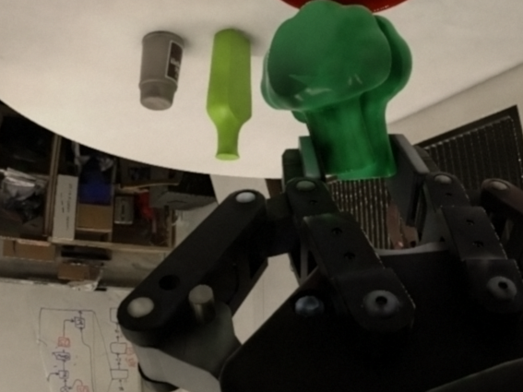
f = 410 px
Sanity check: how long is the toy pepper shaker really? 7.7cm
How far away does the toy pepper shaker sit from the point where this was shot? 36.2cm
